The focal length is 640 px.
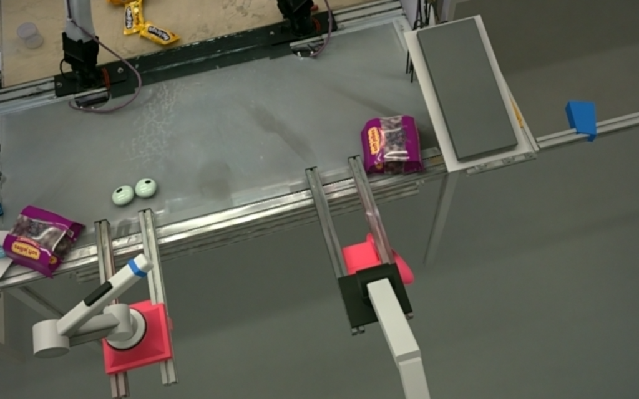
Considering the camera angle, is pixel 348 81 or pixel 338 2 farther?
pixel 338 2

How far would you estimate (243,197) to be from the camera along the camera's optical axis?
160.2 centimetres

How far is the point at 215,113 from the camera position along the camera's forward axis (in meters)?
1.723

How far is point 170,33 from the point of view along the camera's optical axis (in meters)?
1.827

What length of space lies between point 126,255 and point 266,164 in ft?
1.349

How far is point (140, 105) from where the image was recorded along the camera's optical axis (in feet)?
5.739

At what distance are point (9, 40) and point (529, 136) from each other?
1.504 meters

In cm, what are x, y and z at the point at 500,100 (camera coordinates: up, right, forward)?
(20.1, 36.6, 129.4)

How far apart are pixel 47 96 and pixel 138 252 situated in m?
0.560

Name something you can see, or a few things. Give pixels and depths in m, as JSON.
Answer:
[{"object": "grey rectangular panel", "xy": [478, 104], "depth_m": 1.291}, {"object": "purple candy bag", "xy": [43, 235], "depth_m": 1.499}, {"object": "yellow candy bag", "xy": [160, 32], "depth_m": 1.833}]

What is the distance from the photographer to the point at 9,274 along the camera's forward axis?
1543 millimetres

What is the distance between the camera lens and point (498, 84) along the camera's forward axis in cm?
132.3

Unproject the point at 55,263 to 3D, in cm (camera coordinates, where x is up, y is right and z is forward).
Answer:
(-15.3, -63.0, 152.9)

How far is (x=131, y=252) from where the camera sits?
1.558 m

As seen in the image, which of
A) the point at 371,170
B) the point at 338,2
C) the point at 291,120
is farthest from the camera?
the point at 338,2

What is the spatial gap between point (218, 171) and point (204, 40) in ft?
1.462

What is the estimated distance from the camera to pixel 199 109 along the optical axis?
5.683ft

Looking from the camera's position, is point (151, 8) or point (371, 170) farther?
point (151, 8)
